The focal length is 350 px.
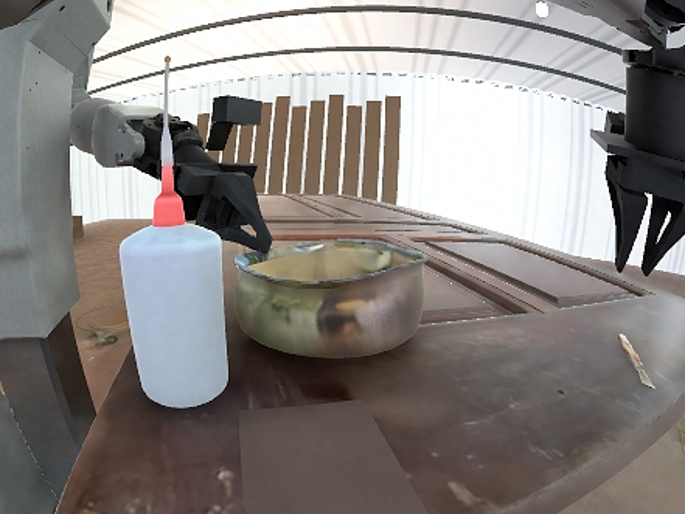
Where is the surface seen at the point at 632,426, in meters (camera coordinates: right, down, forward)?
(0.186, 0.098, 0.148)

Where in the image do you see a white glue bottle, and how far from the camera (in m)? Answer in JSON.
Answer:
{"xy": [156, 277], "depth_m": 0.139}

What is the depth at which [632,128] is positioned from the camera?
0.564ft

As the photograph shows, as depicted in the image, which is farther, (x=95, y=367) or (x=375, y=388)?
(x=95, y=367)

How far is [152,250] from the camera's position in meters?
0.137

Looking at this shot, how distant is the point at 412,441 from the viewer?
0.152m

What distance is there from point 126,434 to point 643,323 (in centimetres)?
51.0

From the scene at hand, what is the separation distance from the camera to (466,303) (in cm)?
37.0

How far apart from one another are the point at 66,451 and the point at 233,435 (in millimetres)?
519

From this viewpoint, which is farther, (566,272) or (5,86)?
(566,272)

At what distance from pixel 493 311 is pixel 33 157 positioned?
589mm

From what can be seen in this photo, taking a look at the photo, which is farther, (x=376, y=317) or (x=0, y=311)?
(x=0, y=311)

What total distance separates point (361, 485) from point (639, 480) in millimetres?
1493

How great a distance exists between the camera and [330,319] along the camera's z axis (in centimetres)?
21.3

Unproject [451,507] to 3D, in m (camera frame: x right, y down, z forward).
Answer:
(0.047, 0.099, 0.112)

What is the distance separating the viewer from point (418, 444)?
5.91 inches

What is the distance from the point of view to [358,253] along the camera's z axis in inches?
13.84

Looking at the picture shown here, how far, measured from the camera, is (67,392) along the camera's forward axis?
392 mm
